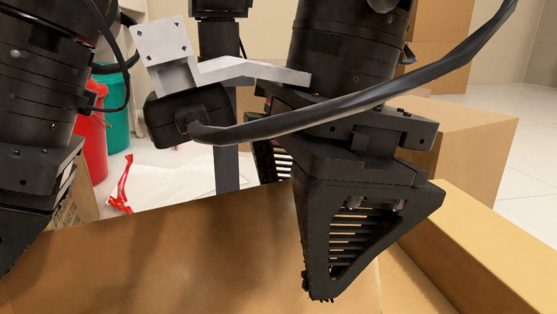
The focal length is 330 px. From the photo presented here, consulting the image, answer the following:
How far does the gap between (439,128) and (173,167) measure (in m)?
0.763

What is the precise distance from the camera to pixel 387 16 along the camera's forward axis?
0.469ft

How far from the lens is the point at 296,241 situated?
21.5cm

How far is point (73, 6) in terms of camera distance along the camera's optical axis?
150mm

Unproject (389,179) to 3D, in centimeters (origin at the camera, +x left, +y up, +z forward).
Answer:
(-4.4, -0.9, 12.8)

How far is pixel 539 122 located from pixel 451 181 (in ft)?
4.355

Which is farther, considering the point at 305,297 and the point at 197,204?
the point at 305,297

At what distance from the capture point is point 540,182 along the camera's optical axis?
95.1cm

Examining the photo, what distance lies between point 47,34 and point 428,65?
168 mm

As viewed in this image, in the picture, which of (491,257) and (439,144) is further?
(439,144)

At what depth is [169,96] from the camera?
150 millimetres

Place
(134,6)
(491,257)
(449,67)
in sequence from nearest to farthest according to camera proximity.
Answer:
(449,67), (491,257), (134,6)

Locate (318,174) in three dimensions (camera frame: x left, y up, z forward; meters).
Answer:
(-0.015, -0.006, 0.119)

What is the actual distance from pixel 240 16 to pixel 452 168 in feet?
1.609

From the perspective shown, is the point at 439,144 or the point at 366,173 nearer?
the point at 366,173

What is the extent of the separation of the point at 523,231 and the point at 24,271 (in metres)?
0.432

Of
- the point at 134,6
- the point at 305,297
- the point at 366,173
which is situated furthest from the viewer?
the point at 134,6

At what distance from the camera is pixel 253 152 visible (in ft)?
0.760

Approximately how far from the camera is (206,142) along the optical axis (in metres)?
0.106

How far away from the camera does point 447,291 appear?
34.6cm

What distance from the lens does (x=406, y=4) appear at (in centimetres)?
15.2

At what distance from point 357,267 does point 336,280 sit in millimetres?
12

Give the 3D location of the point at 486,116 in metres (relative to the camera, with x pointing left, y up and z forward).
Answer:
(-0.452, 0.088, 0.708)
